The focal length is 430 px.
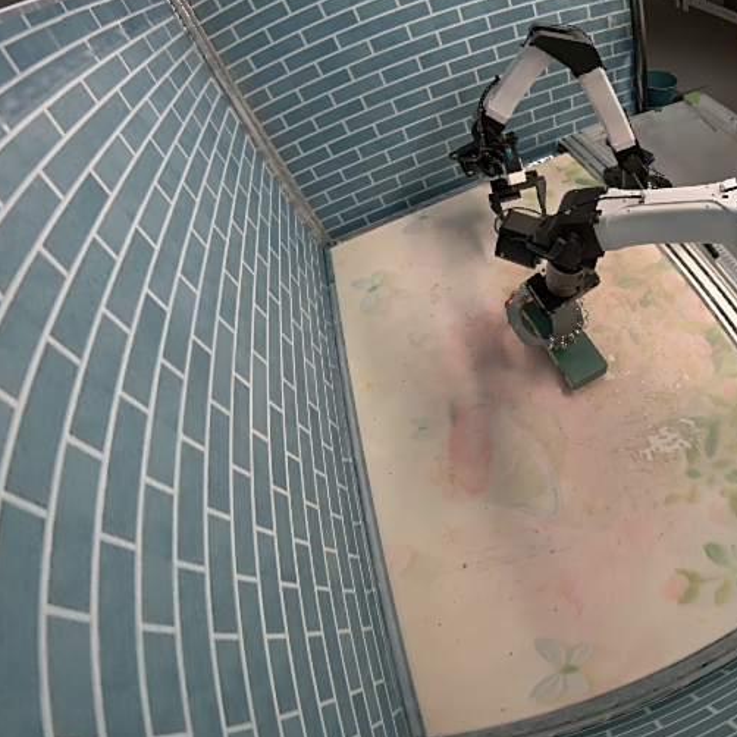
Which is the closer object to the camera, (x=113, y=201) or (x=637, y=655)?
(x=113, y=201)

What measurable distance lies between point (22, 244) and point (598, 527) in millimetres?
751

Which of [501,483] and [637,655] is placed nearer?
[637,655]

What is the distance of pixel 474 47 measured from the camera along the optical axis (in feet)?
2.462

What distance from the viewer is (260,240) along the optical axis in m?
0.746

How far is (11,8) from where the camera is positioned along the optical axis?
202 millimetres

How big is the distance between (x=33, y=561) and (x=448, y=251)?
0.924 metres

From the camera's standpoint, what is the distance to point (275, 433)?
0.573m

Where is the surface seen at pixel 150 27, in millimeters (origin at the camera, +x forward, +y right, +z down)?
(486, -383, -544)

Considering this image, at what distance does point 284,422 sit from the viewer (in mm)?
610

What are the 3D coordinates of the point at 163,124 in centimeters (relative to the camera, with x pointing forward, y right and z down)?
(49.3, -30.2, -33.4)

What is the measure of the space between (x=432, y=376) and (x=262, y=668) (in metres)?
0.577

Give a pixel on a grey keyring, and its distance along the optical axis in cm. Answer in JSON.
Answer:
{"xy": [574, 320], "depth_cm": 64.9}

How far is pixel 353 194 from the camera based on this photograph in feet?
3.469

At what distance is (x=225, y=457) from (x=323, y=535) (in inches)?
8.81

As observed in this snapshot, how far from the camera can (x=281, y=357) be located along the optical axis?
2.212 ft

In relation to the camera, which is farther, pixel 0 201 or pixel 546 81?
pixel 546 81

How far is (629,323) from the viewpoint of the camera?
676mm
